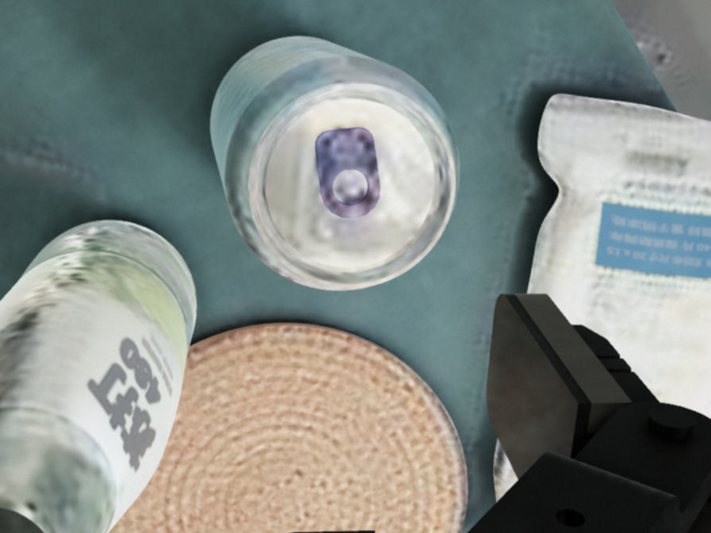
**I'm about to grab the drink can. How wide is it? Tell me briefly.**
I'd estimate 64 millimeters.

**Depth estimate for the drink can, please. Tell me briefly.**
I'd say 257 millimeters.

